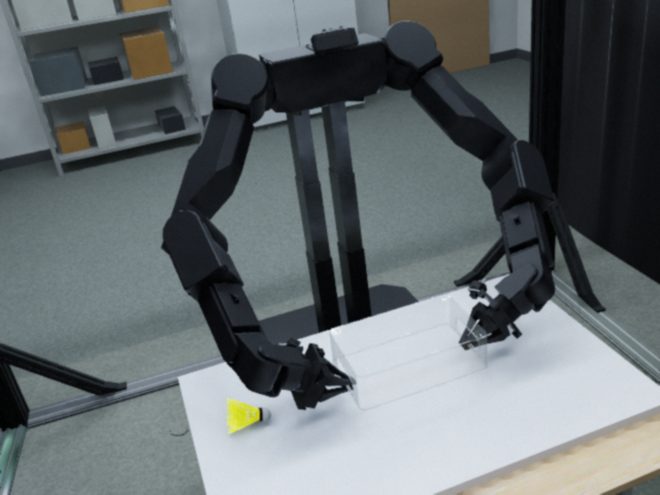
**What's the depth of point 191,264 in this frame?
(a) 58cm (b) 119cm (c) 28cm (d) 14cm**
(b)

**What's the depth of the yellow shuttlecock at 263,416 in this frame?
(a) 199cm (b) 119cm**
(b)

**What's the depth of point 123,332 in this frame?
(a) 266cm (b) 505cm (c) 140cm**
(a)

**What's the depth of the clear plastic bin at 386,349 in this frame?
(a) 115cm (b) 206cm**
(a)

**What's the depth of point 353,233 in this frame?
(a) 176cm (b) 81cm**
(a)

